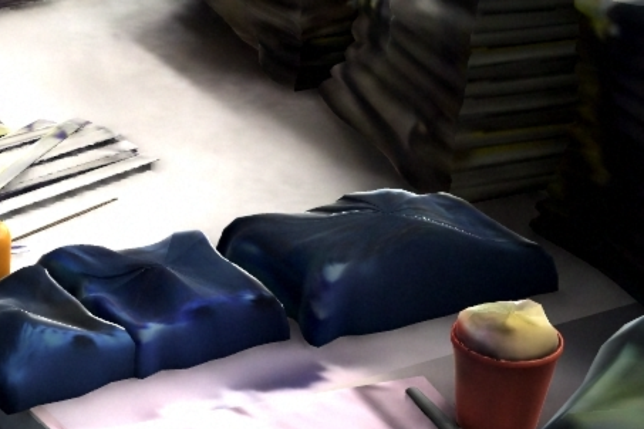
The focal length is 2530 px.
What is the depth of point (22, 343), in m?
2.910
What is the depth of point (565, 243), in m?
3.248
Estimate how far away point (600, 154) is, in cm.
318.3
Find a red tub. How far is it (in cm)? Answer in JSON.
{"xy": [499, 398], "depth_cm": 279.5}
